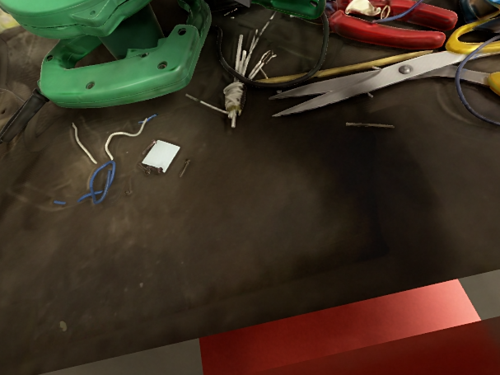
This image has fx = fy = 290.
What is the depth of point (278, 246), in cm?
24.7
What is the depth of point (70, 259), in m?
0.296
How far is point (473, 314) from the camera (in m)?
0.559
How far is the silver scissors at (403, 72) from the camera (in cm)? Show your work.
True size ≈ 20.0 cm
Opposite edges: (293, 113), (483, 43)
Apparent size = √((483 - 293)² + (113 - 43)²) = 202 px
Distance from the camera = focal length × true size / apparent size = 290 × 20.0 / 202 = 28.7 cm
